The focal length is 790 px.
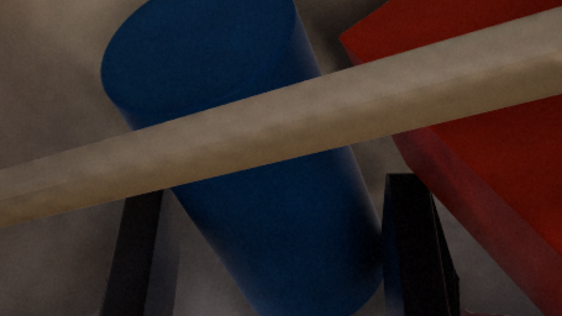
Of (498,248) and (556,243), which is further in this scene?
(498,248)

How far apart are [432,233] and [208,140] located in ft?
0.22

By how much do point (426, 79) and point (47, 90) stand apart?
0.10 metres

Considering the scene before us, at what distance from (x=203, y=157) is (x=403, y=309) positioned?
0.06 meters

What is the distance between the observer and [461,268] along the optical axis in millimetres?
155

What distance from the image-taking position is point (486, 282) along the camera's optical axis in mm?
151

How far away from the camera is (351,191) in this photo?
0.418ft

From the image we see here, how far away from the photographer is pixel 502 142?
0.08m

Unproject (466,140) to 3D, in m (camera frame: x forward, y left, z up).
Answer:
(0.086, -0.020, 0.002)

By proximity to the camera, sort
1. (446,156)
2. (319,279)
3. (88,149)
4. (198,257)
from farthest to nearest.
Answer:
(198,257) > (319,279) > (446,156) > (88,149)

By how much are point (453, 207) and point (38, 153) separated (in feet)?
0.26

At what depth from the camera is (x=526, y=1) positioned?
9.5cm

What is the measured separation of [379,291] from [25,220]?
0.10 metres

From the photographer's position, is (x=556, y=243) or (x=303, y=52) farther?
(x=303, y=52)

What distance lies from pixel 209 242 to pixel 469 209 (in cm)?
4.8

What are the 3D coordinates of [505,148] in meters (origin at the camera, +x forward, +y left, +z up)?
(0.083, -0.024, 0.001)

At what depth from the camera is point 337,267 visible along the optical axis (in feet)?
0.43

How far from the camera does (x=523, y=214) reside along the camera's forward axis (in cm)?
7.7

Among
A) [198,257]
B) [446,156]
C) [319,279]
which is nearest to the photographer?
[446,156]

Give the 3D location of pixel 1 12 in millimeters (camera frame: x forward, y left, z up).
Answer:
(129, 45, 23)

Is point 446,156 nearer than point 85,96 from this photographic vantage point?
Yes

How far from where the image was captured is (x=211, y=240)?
12.8 centimetres

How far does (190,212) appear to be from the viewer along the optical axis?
124mm
